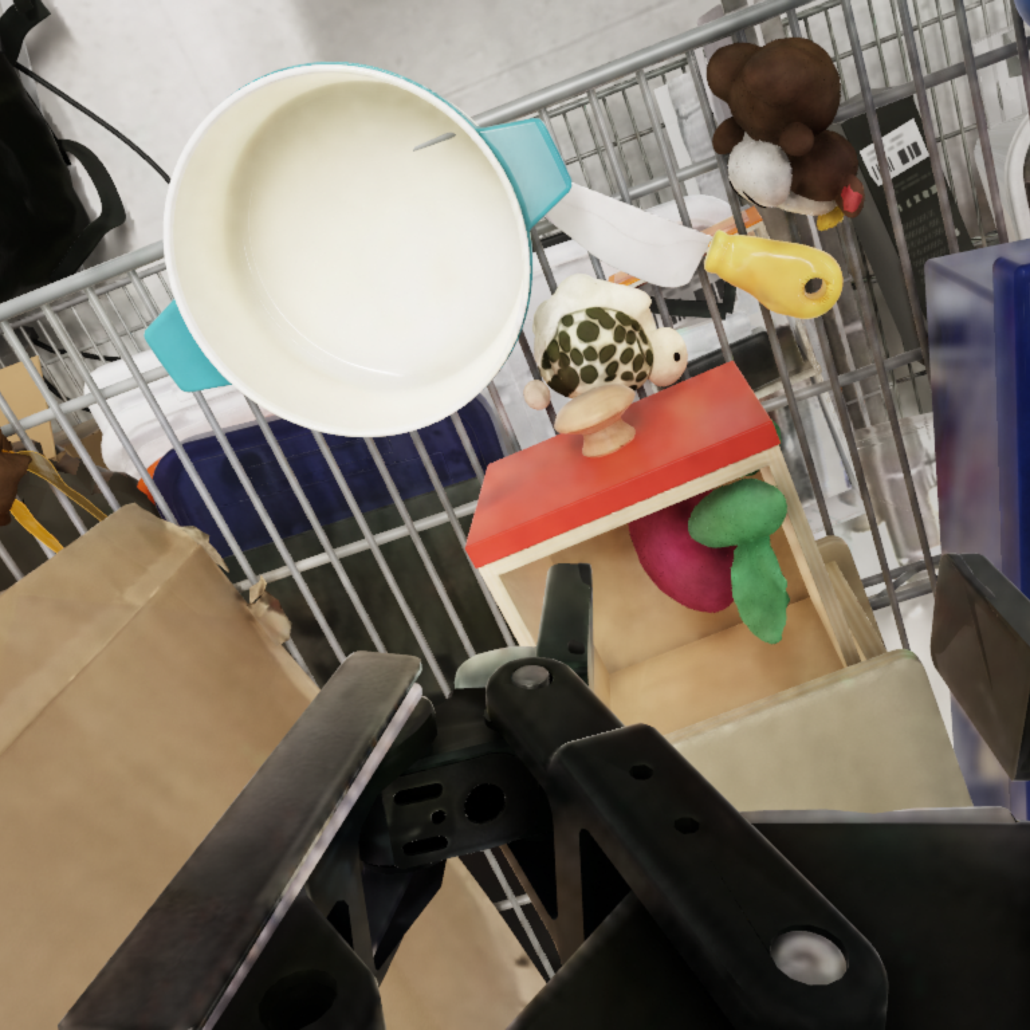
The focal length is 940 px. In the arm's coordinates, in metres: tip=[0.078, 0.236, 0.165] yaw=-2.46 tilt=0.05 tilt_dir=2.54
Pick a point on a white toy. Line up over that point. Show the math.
White toy: at (598, 345)
Spot straight below the gripper: (662, 338)
Error right in the image ≈ -0.026 m
Error up in the image ≈ -0.001 m
Image right, in the arm's axes = (cos(yaw), sin(yaw)) = (cos(-2.46), sin(-2.46)) = (-0.777, -0.630)
Image up, in the arm's axes = (-sin(yaw), cos(yaw)) = (0.630, -0.777)
Move = error right × image right + error up × image up = -0.026 × (-0.777, -0.630) + (-0.001) × (0.630, -0.777) = (0.020, 0.017) m
Target = tip + move = (0.078, 0.236) + (0.020, 0.017) = (0.098, 0.253) m
Length of the move = √(0.020² + 0.017²) = 0.026 m
Lined up to begin with (within 0.02 m)? 0.026 ≥ 0.02, so no
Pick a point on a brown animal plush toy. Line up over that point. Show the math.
Brown animal plush toy: at (793, 176)
Spot straight below the gripper: (662, 338)
Error right in the image ≈ 0.048 m
Error up in the image ≈ 0.059 m
Image right, in the arm's axes = (cos(yaw), sin(yaw)) = (cos(-2.46), sin(-2.46)) = (-0.777, -0.630)
Image up, in the arm's axes = (-sin(yaw), cos(yaw)) = (0.630, -0.777)
Move = error right × image right + error up × image up = 0.048 × (-0.777, -0.630) + 0.059 × (0.630, -0.777) = (0.000, -0.076) m
Target = tip + move = (0.078, 0.236) + (0.000, -0.076) = (0.078, 0.160) m
Length of the move = √(0.000² + (-0.076)²) = 0.076 m
Lined up to begin with (within 0.02 m)? 0.076 ≥ 0.02, so no
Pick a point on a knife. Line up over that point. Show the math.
Knife: at (652, 235)
Spot straight below the gripper: (662, 338)
Error right in the image ≈ -0.003 m
Error up in the image ≈ 0.038 m
Image right, in the arm's axes = (cos(yaw), sin(yaw)) = (cos(-2.46), sin(-2.46)) = (-0.777, -0.630)
Image up, in the arm's axes = (-sin(yaw), cos(yaw)) = (0.630, -0.777)
Move = error right × image right + error up × image up = -0.003 × (-0.777, -0.630) + 0.038 × (0.630, -0.777) = (0.026, -0.028) m
Target = tip + move = (0.078, 0.236) + (0.026, -0.028) = (0.104, 0.208) m
Length of the move = √(0.026² + (-0.028)²) = 0.038 m
Lined up to begin with (within 0.02 m)? 0.038 ≥ 0.02, so no
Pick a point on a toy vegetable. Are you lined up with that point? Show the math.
Toy vegetable: at (731, 547)
Spot straight below the gripper: (662, 338)
Error right in the image ≈ 0.022 m
Error up in the image ≈ -0.072 m
Image right, in the arm's axes = (cos(yaw), sin(yaw)) = (cos(-2.46), sin(-2.46)) = (-0.777, -0.630)
Image up, in the arm's axes = (-sin(yaw), cos(yaw)) = (0.630, -0.777)
Move = error right × image right + error up × image up = 0.022 × (-0.777, -0.630) + (-0.072) × (0.630, -0.777) = (-0.062, 0.042) m
Target = tip + move = (0.078, 0.236) + (-0.062, 0.042) = (0.016, 0.278) m
Length of the move = √((-0.062)² + 0.042²) = 0.075 m
Lined up (within 0.02 m)? 0.075 ≥ 0.02, so no
